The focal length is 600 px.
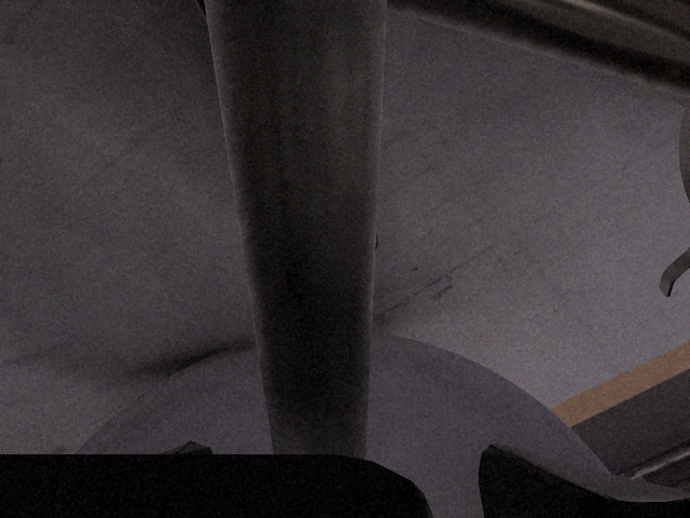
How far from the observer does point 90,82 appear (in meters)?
0.15

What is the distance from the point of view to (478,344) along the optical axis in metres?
0.31

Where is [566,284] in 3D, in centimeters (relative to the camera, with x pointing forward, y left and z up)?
(28.5, -10.5, -1.2)

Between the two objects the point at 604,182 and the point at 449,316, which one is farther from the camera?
the point at 449,316

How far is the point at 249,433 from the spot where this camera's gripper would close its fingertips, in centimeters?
9.6

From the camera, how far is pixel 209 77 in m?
0.16

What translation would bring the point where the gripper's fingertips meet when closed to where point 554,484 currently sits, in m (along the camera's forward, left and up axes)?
(-0.047, -0.032, 0.007)

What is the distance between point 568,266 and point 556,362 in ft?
0.31

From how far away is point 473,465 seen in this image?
0.21 meters

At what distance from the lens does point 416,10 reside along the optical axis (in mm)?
82

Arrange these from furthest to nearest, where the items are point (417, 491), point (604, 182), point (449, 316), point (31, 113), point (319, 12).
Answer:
point (449, 316)
point (604, 182)
point (31, 113)
point (319, 12)
point (417, 491)

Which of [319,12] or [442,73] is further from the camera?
[442,73]

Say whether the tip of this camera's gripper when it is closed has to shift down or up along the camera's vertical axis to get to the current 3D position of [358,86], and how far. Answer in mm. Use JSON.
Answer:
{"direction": "up", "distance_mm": 59}

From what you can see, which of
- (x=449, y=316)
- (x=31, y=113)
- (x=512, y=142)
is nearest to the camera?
(x=31, y=113)

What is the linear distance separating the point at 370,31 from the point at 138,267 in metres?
0.16

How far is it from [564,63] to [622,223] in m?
0.10

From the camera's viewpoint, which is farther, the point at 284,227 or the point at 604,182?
the point at 604,182

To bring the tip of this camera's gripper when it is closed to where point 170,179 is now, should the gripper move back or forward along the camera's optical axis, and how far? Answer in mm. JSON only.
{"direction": "forward", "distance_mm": 44}

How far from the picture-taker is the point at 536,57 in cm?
18.2

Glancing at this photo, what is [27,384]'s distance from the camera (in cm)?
23.6

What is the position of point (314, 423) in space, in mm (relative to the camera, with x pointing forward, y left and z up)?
(99, 5, -27)

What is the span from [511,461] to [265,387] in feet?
0.16

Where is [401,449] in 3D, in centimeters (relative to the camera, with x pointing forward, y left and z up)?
(21.7, -2.0, -6.9)

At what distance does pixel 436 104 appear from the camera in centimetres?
18.5

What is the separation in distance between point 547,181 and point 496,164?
27mm

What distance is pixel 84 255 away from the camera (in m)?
0.19

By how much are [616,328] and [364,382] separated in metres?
0.28
